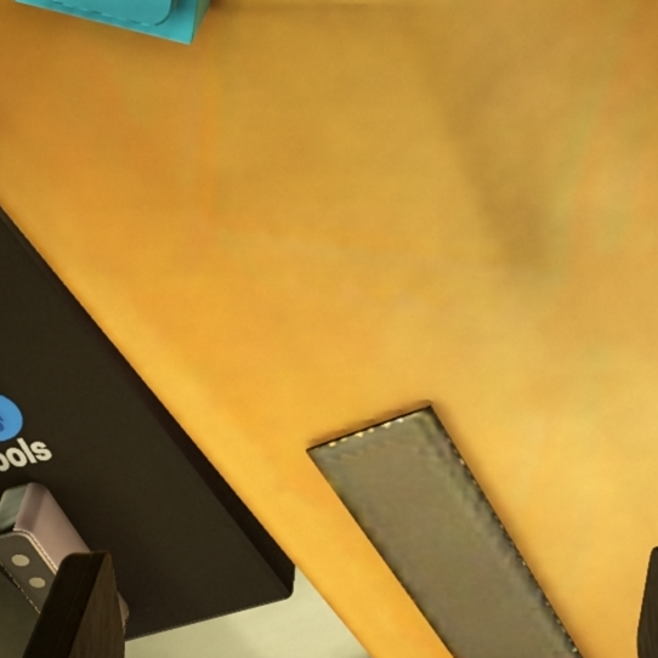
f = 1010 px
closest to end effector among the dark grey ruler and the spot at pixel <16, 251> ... the dark grey ruler
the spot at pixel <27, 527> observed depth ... 14.0 in
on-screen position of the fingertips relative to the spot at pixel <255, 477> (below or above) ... below
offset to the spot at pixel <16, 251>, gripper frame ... 4.4 in left; 0.8 in down; 6.5 in forward
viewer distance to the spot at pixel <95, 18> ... 5.5 in
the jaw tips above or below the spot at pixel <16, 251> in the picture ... below
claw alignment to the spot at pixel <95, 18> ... 1.5 in left; 3.0 in up
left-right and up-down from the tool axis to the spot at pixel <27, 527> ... 4.8 in left; 4.8 in down
